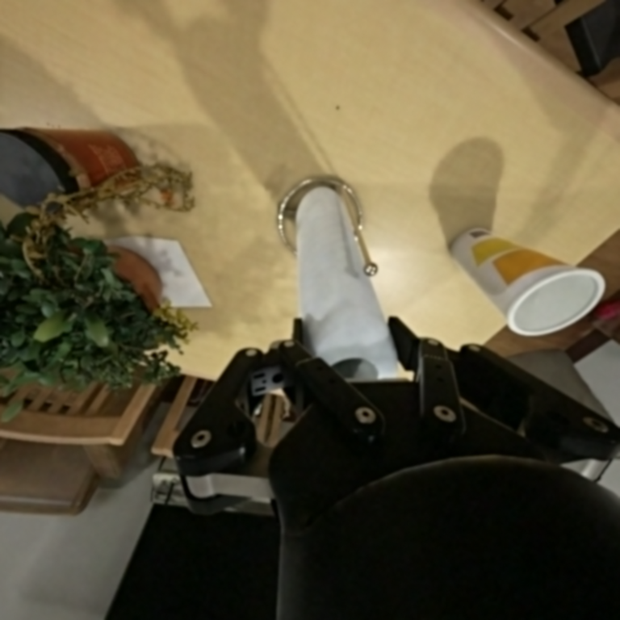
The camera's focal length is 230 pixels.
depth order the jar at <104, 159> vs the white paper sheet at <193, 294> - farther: white paper sheet
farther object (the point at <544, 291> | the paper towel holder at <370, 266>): point at <544, 291>
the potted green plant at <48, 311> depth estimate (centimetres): 19.9
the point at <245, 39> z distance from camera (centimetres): 25.8
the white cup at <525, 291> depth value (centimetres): 25.4
